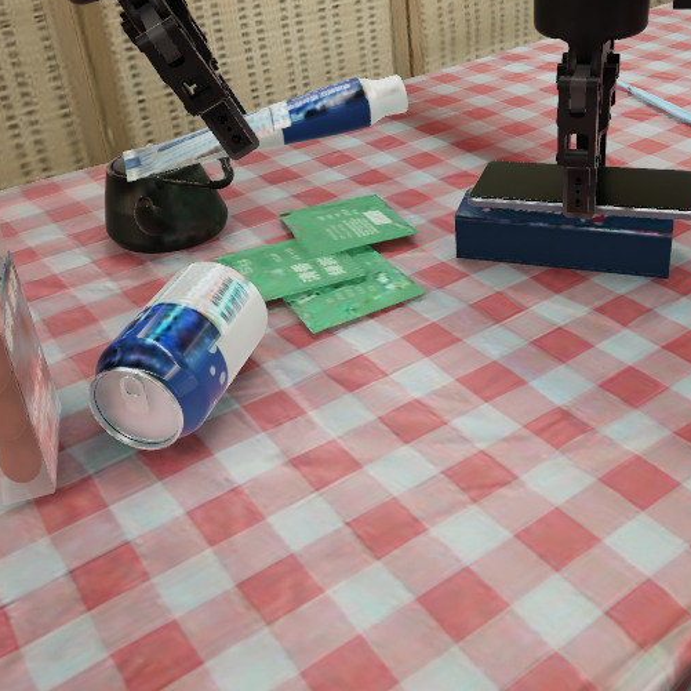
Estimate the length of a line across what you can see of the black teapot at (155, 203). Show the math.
True size ~ 9.3 cm
Edge pixels: (105, 203), (226, 205)
Apparent size = sqrt((226 - 105)**2 + (205 - 203)**2) = 121 px
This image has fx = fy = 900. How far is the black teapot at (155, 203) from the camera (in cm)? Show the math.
Depth = focal length * true size / apparent size = 900 * 9.3 / 121 = 69.2 cm
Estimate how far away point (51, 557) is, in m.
0.44
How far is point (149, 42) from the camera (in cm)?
49.9
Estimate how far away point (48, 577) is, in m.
0.43
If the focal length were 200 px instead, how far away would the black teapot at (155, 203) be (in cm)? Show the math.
Depth = focal length * true size / apparent size = 200 * 9.3 / 121 = 15.4 cm
